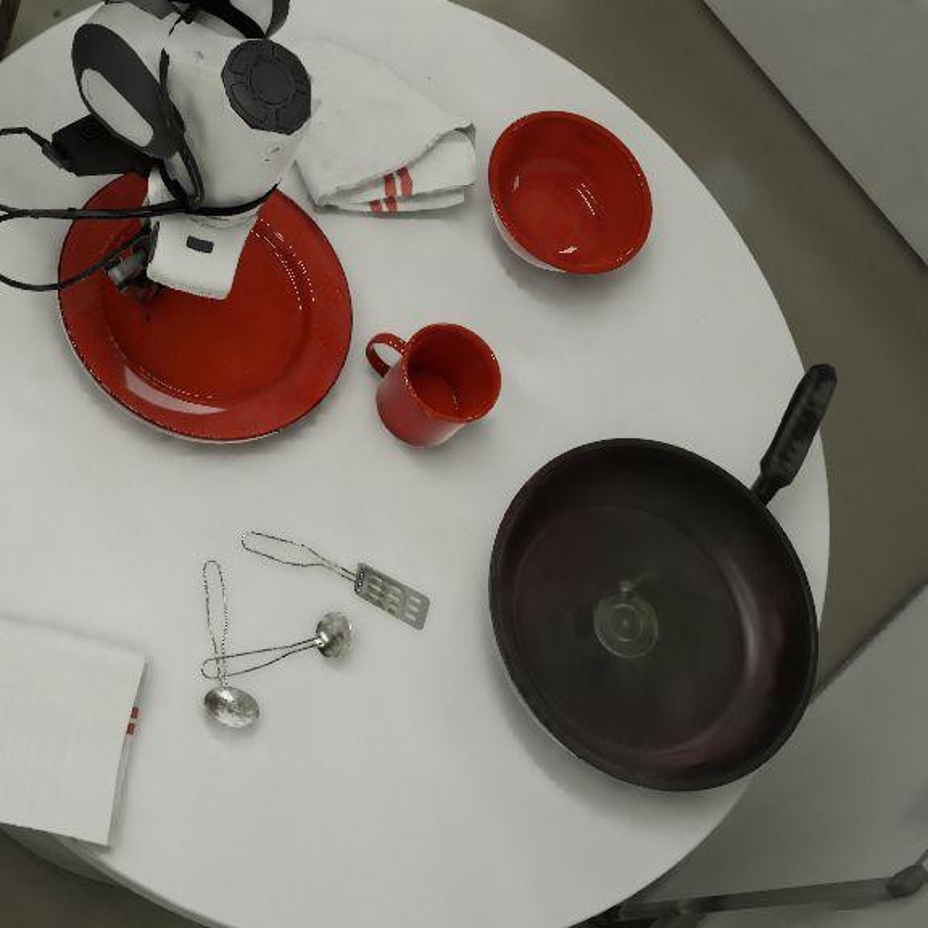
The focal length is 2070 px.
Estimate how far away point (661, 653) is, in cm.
182.5
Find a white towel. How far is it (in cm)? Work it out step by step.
Position in the image: (53, 719)
Edge pixels: (18, 826), (60, 630)
Span in the image = √((60 - 18)² + (826 - 630)²) = 200 px
Real span ≈ 15.6 cm
Depth = focal length · real span / span in the image = 2070 · 15.6 / 200 = 161.5 cm
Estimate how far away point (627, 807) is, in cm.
176.9
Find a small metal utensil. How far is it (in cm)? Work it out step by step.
Position in the image: (366, 569)
Edge pixels: (252, 531), (426, 613)
Span in the image = √((426 - 252)² + (613 - 531)²) = 192 px
Real span ≈ 16.6 cm
Depth = focal length · real span / span in the image = 2070 · 16.6 / 192 = 179.0 cm
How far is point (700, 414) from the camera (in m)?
1.929
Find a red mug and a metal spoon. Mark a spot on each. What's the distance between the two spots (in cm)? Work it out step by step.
Red mug: at (418, 413), depth ≈ 175.9 cm
Metal spoon: at (226, 717), depth ≈ 165.9 cm
Gap in the image plane ≈ 29.4 cm
Depth gap = 175.9 - 165.9 = 10.0 cm
Straight-line distance = √(gap in the image plane² + depth gap²) = √(29.4² + 10.0²) = 31.1 cm
